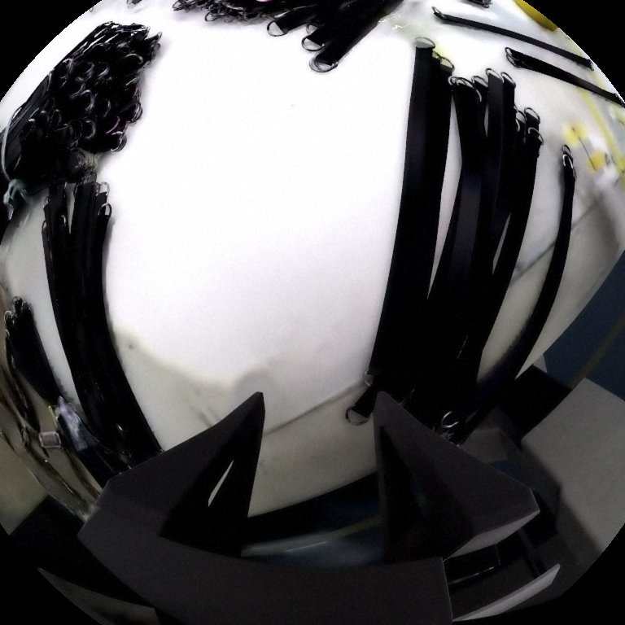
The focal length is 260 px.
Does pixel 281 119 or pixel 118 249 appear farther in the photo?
pixel 118 249

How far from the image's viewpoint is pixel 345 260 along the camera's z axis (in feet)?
0.669

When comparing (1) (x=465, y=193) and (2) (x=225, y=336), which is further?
(2) (x=225, y=336)

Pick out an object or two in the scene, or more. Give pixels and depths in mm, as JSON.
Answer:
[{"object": "black strap", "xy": [414, 310], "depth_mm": 204}]

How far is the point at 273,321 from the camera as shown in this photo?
0.712 feet

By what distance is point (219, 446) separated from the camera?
0.199ft

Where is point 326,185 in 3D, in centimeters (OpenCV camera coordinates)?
(1.1, -10.3, 19.2)

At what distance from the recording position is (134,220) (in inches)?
8.07

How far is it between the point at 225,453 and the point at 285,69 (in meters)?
0.289

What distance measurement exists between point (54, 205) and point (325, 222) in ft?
1.141

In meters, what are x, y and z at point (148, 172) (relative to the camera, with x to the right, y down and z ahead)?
(-0.162, -0.139, 0.195)

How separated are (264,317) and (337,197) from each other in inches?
4.59

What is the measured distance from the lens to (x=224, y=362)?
0.747 feet

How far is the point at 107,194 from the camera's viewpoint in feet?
0.649

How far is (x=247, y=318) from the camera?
218mm

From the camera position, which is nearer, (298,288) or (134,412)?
(298,288)

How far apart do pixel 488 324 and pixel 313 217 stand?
182 mm

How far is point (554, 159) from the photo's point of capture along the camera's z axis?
16.3cm
